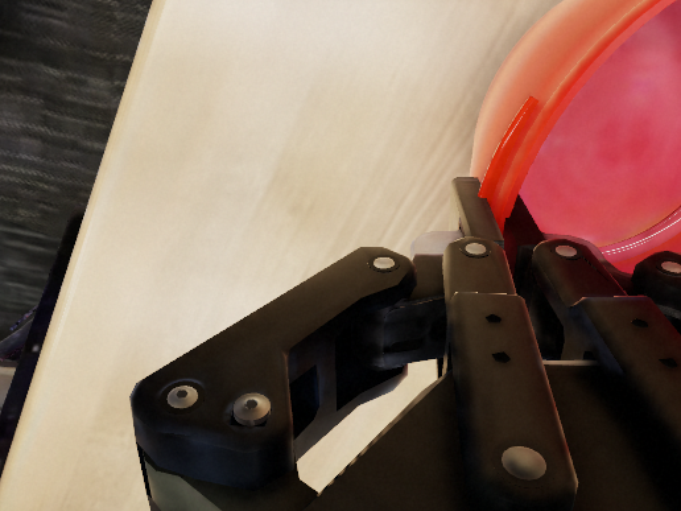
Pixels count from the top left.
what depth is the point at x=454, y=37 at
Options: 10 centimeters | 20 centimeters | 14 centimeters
20 centimeters
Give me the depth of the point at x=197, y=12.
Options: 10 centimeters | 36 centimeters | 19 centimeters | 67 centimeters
19 centimeters
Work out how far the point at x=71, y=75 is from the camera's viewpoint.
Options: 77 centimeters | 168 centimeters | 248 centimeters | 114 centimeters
114 centimeters
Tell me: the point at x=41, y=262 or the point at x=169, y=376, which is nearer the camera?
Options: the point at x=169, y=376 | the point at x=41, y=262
the point at x=169, y=376
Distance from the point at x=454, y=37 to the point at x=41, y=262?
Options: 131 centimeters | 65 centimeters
131 centimeters
